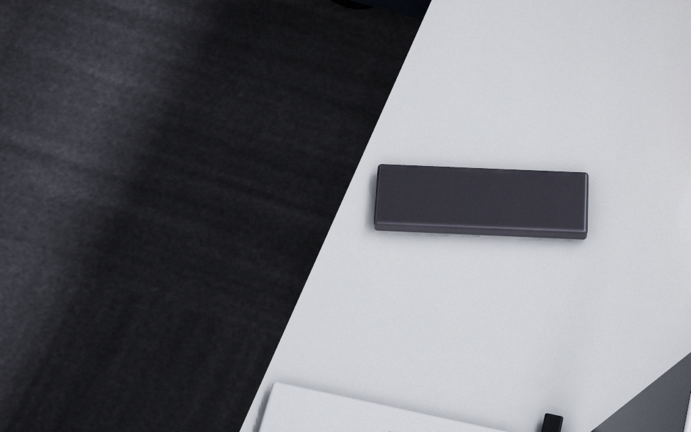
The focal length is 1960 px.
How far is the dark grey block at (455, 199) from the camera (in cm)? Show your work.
Real span ≈ 15.6 cm
Endpoints: (375, 196), (588, 206)
Apparent span = sqrt((588 - 375)^2 + (206 - 196)^2) = 213 px
Depth = focal length * real span / apparent span = 1960 * 15.6 / 213 = 143.5 cm
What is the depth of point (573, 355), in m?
1.39
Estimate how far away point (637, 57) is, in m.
1.51
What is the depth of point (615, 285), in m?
1.41
